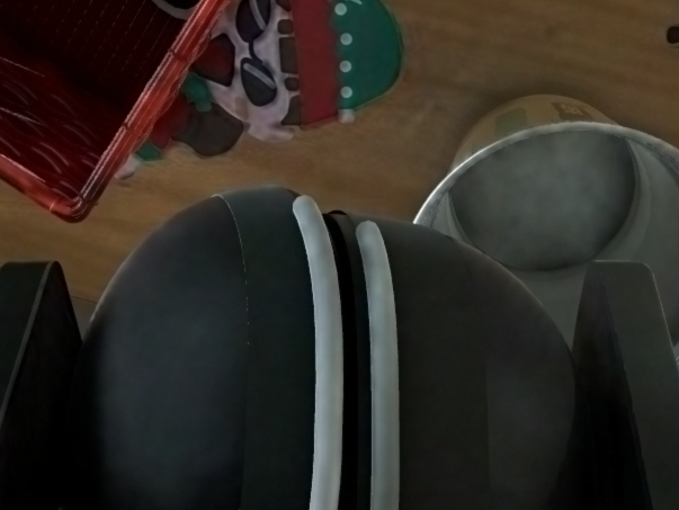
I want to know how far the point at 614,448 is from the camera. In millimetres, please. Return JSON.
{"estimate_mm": 112}
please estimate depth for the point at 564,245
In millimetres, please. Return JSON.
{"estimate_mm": 415}
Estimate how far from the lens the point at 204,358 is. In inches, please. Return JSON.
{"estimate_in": 4.0}
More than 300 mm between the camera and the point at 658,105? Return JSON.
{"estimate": true}
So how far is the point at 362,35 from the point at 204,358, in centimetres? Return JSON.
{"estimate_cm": 31.2}
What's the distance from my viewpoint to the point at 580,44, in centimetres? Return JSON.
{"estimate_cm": 39.3}
